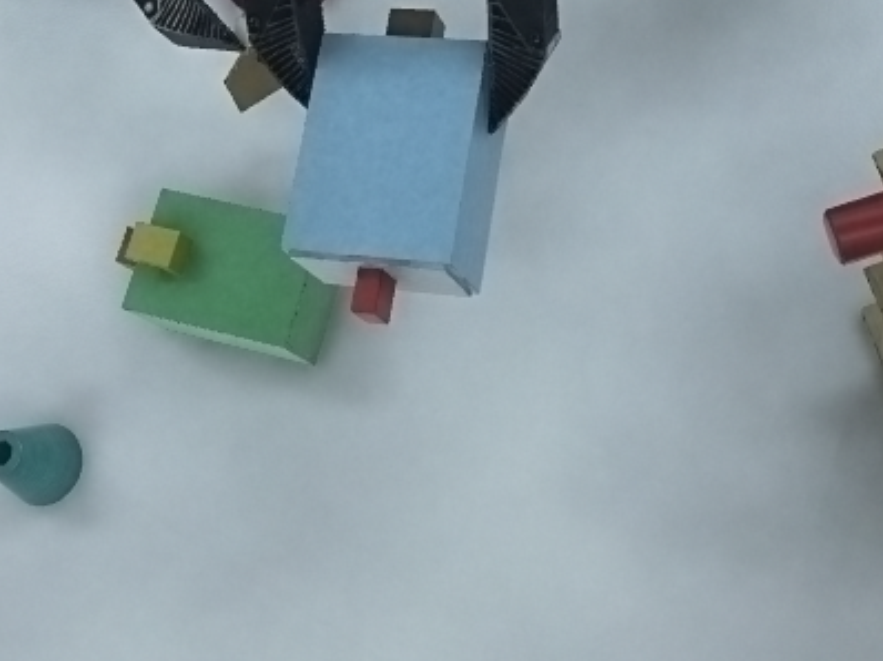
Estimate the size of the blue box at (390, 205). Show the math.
Real size ≈ 14.7 cm
Edge pixels: (371, 323), (423, 9)
Apparent size = √((423 - 371)² + (323 - 9)²) = 318 px
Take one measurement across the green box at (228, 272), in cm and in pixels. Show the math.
Real size ≈ 12.5 cm
Edge pixels: (122, 246), (334, 299)
Apparent size = √((334 - 122)² + (299 - 246)²) = 219 px
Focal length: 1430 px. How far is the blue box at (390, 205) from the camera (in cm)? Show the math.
Distance from the camera = focal length × real size / apparent size = 1430 × 14.7 / 318 = 66.1 cm
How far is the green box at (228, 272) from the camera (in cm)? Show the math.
Distance from the camera = focal length × real size / apparent size = 1430 × 12.5 / 219 = 81.6 cm
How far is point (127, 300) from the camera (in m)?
0.821
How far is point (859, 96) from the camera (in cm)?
81.7
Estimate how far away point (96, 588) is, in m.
0.832
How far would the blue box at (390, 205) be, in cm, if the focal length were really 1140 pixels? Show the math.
Distance from the camera = focal length × real size / apparent size = 1140 × 14.7 / 318 = 52.7 cm
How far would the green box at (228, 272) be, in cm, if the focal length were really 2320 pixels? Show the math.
Distance from the camera = focal length × real size / apparent size = 2320 × 12.5 / 219 = 132.4 cm
